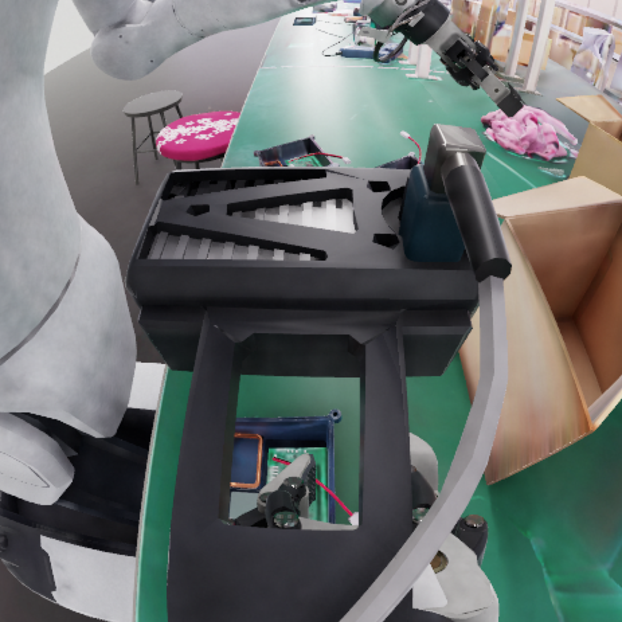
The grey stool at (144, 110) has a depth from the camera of 163.1 centimeters.
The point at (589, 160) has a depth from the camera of 39.7 centimeters.
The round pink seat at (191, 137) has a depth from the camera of 128.4 centimeters.
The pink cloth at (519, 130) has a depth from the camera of 55.7 centimeters.
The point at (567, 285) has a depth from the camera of 30.9 centimeters.
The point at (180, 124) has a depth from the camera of 136.9 centimeters.
